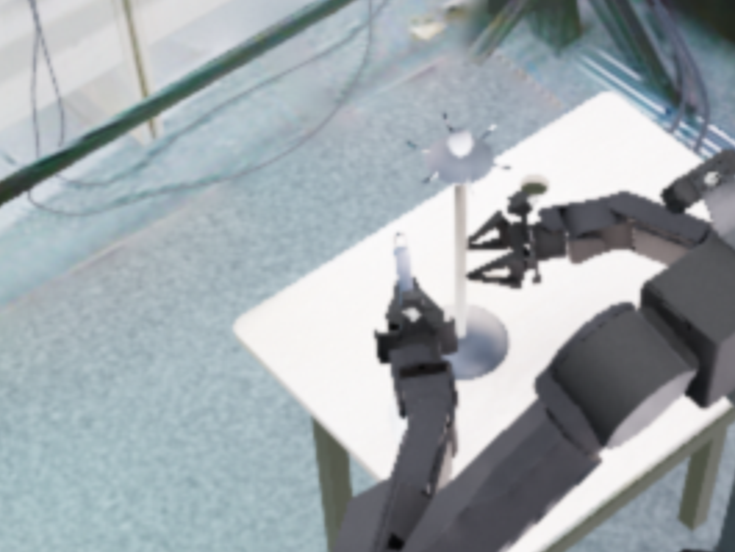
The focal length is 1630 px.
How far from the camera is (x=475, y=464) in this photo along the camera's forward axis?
1.724 meters

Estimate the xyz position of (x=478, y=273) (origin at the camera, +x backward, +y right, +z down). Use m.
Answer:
(-2.295, 0.156, -0.004)

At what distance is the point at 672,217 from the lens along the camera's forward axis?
88.30 inches

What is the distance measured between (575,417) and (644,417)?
0.249 feet

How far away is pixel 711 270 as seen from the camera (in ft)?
5.577

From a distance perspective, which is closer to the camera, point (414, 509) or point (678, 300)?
point (678, 300)

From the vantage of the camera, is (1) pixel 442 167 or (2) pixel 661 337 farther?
(1) pixel 442 167

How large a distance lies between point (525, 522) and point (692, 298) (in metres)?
0.293

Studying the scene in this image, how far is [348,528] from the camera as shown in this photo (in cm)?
181.5

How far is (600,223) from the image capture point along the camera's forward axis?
7.461 ft

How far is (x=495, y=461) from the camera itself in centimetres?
169.4

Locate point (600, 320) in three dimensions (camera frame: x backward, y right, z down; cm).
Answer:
(-165.1, 23.7, 4.5)

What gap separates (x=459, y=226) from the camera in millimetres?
2238

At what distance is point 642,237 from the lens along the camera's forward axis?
2.262 meters

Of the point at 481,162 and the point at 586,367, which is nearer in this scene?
the point at 586,367

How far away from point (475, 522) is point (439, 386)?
1.024ft

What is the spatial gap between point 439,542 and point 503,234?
738mm
